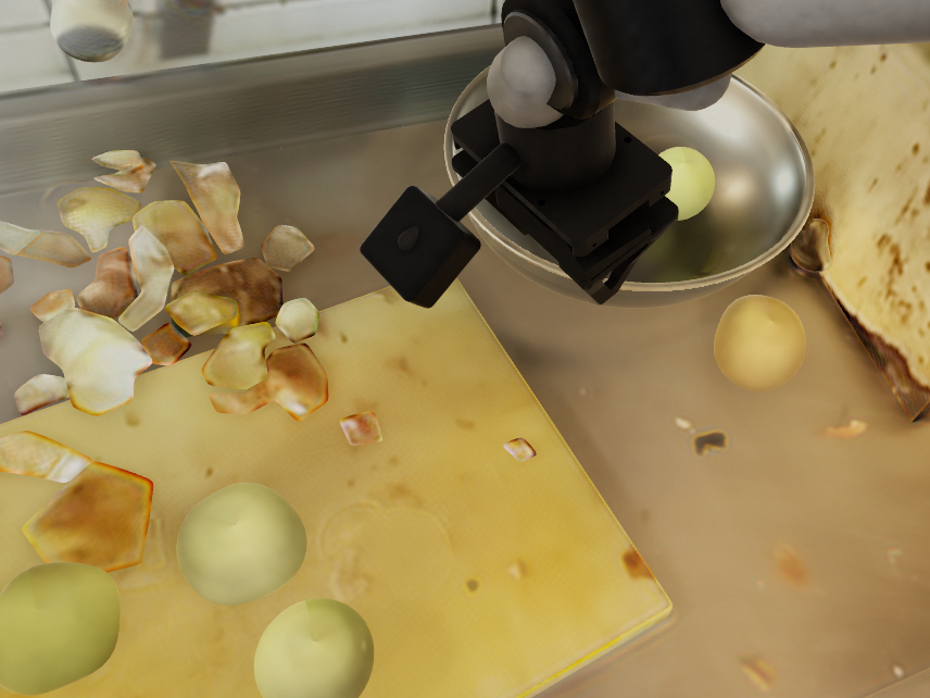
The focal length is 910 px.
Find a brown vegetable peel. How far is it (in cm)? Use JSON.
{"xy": [293, 390], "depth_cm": 57.5}
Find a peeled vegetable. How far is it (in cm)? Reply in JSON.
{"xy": [253, 549], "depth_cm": 46.6}
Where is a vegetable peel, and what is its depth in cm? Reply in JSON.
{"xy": [101, 373], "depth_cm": 55.5}
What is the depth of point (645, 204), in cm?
45.0
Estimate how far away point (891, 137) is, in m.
0.605
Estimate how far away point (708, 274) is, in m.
0.674
